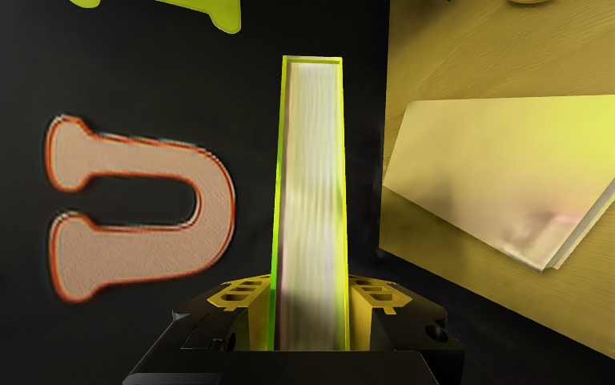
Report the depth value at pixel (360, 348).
~82 mm.
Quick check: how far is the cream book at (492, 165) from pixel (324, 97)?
~259 mm.
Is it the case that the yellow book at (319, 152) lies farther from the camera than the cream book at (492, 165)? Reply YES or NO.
NO.
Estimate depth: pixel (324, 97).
~119 mm.
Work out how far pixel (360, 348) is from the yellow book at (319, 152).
~96 mm.
